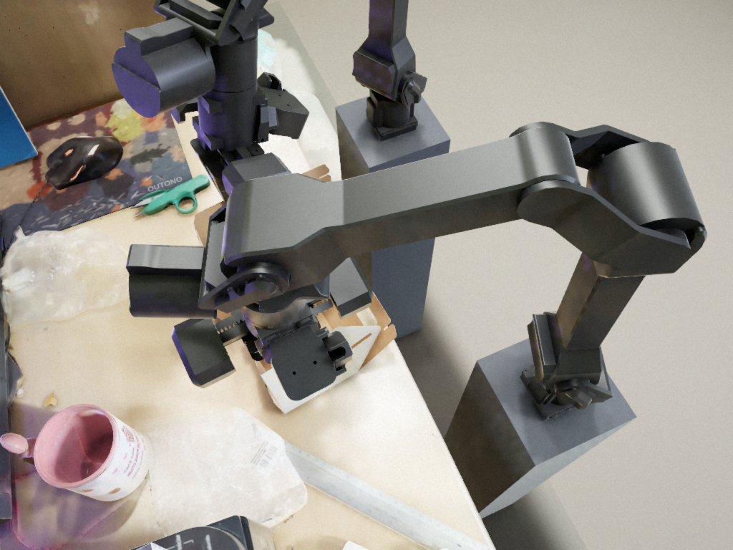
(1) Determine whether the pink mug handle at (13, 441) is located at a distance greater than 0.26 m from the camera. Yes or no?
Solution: Yes.
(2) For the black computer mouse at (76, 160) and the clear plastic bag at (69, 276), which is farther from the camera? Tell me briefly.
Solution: Farther: the black computer mouse
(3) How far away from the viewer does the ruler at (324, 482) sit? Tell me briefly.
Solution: Around 0.652 m.
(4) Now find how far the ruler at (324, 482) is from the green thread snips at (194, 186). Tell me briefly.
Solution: roughly 0.463 m
